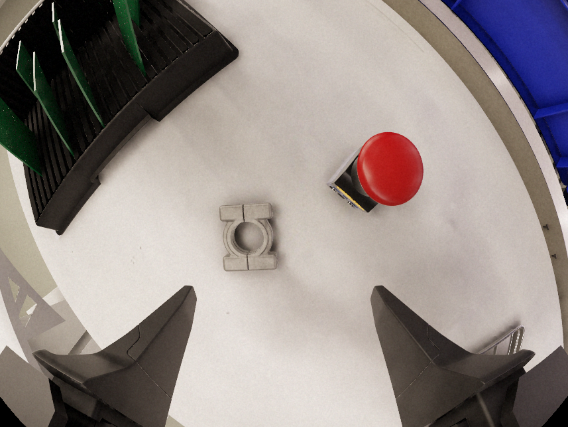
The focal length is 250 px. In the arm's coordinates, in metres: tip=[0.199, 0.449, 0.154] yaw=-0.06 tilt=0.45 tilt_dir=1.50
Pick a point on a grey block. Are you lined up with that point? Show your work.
Grey block: at (261, 261)
Spot straight below the gripper: (283, 260)
Gap right in the picture ~ -0.015 m
Gap up in the picture ~ 0.003 m
Picture right, in the arm's axes = (cos(yaw), sin(yaw)) = (cos(-0.06), sin(-0.06)) = (0.998, -0.060)
Picture up, in the arm's axes = (-sin(yaw), cos(yaw)) = (0.060, 0.998)
Move = gap right * picture right + gap up * picture up = -0.015 * (0.998, -0.060) + 0.003 * (0.060, 0.998) = (-0.015, 0.004) m
Target = tip + move = (0.199, 0.449) + (-0.015, 0.004) = (0.184, 0.453) m
Length of the move = sqrt((-0.015)**2 + 0.004**2) = 0.016 m
Lined up (within 0.02 m)? 0.016 < 0.02, so yes
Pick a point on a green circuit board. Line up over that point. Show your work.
Green circuit board: at (85, 92)
Spot straight below the gripper: (283, 260)
Gap right in the picture ~ -0.133 m
Gap up in the picture ~ 0.115 m
Picture right, in the arm's axes = (cos(yaw), sin(yaw)) = (cos(-0.06), sin(-0.06)) = (0.998, -0.060)
Picture up, in the arm's axes = (-sin(yaw), cos(yaw)) = (0.060, 0.998)
Move = gap right * picture right + gap up * picture up = -0.133 * (0.998, -0.060) + 0.115 * (0.060, 0.998) = (-0.126, 0.123) m
Target = tip + move = (0.199, 0.449) + (-0.126, 0.123) = (0.073, 0.572) m
Length of the move = sqrt((-0.126)**2 + 0.123**2) = 0.176 m
Lined up already (within 0.02 m)? 0.176 >= 0.02, so no
